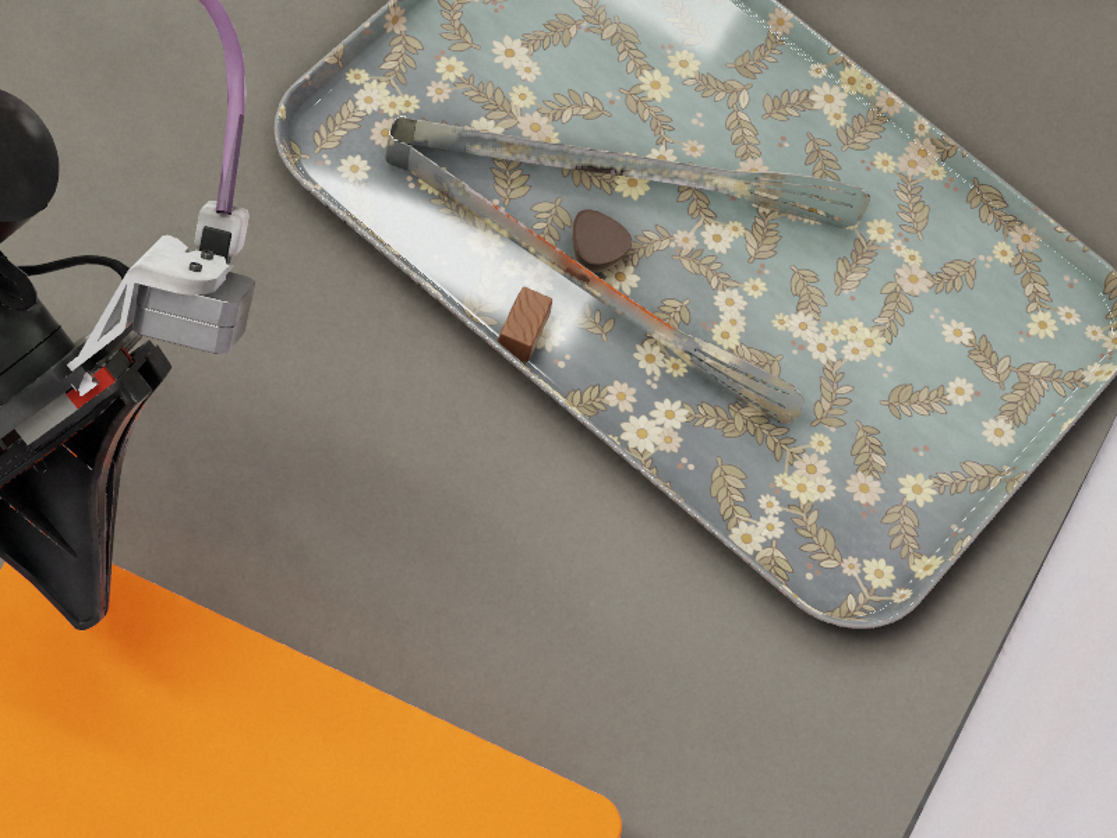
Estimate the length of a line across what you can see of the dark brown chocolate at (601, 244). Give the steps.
Real size ≈ 3.3 cm
Opposite edges: (573, 223), (620, 259)
Apparent size = √((620 - 573)² + (259 - 223)²) = 59 px
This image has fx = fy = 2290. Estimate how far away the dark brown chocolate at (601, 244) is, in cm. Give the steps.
Distance = focal length · real size / apparent size = 2290 · 3.3 / 59 = 128.1 cm
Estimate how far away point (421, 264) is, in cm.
125.8
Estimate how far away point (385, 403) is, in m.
1.229
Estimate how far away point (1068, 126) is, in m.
1.360
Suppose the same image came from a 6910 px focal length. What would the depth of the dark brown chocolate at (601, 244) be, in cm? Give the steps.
Distance = focal length · real size / apparent size = 6910 · 3.3 / 59 = 386.5 cm
